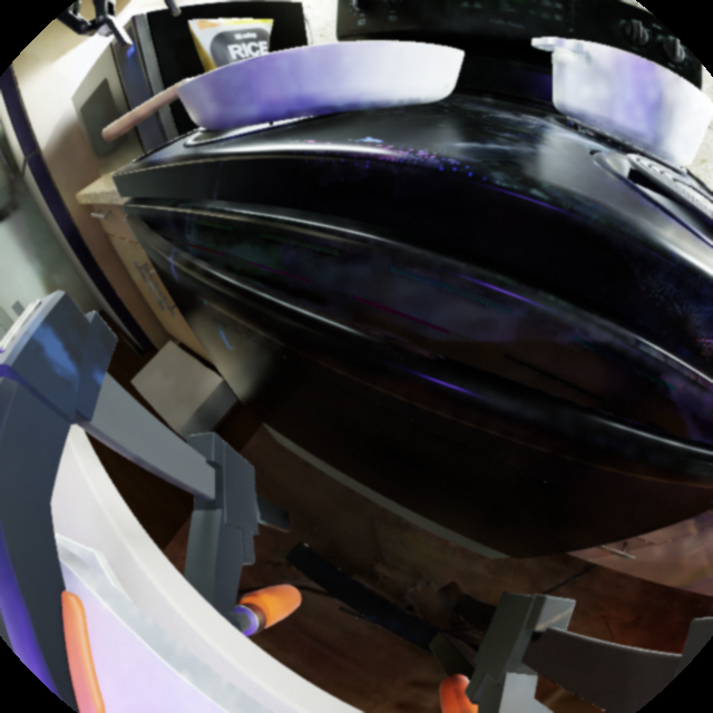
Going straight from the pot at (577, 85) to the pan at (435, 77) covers 23 centimetres.
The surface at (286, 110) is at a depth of 17 centimetres.
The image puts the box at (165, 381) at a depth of 101 centimetres.
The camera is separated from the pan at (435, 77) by 17 centimetres.
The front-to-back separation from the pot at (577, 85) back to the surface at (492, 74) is 20 centimetres.
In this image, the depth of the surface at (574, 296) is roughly 13 centimetres.
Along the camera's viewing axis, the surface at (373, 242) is 17 centimetres out.
